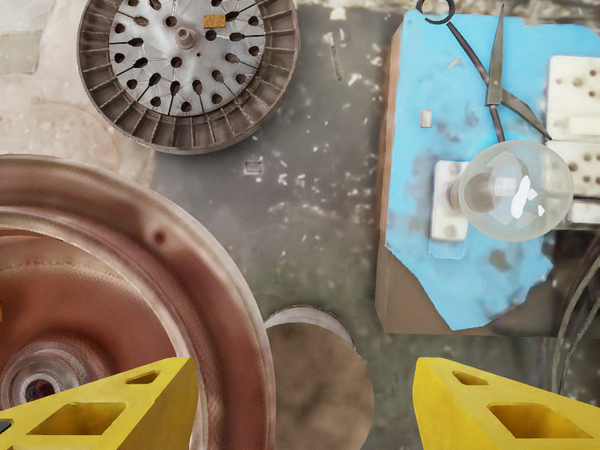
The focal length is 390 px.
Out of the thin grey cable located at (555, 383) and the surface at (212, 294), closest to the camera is the surface at (212, 294).
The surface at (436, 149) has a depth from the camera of 0.292 m.
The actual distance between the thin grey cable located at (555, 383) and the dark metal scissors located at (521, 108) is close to 0.197 m.
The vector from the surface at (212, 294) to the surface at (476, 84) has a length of 0.264 m.
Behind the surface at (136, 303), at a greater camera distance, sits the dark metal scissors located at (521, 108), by 0.130 m.
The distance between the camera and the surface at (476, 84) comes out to 0.296 m.
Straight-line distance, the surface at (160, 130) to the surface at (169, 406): 0.288 m.
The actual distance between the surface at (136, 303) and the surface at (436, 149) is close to 0.231 m.
